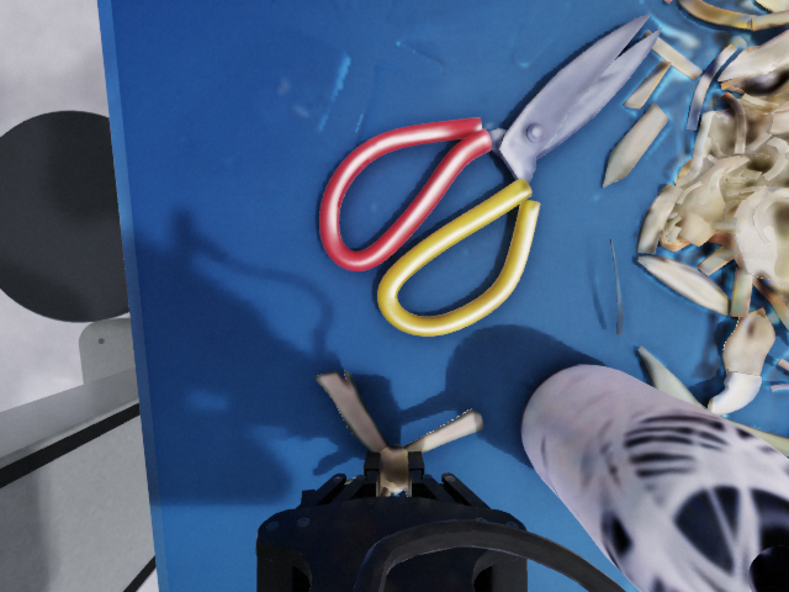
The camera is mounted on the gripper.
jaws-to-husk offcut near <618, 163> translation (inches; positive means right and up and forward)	(+5, +6, +0)
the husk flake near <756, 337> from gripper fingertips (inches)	8
